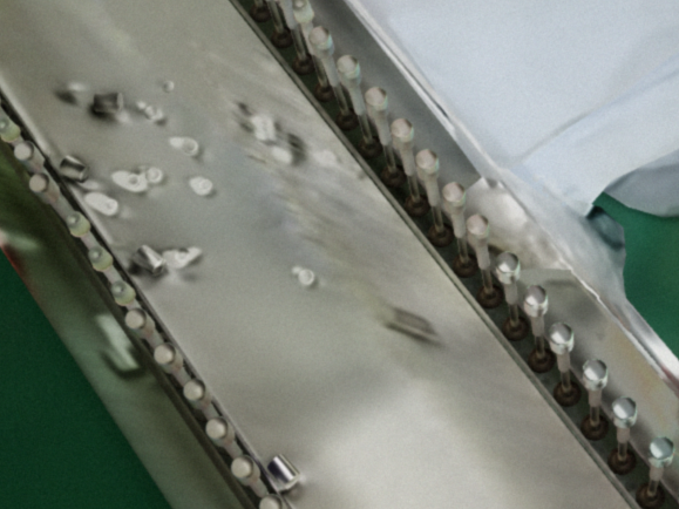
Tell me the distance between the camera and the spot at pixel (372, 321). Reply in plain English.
Maybe 1.83 m.
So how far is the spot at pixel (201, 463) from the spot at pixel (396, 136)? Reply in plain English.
The distance is about 0.45 m.
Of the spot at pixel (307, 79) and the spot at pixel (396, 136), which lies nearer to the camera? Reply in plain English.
The spot at pixel (396, 136) is closer.
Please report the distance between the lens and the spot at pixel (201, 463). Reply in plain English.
About 1.79 m.
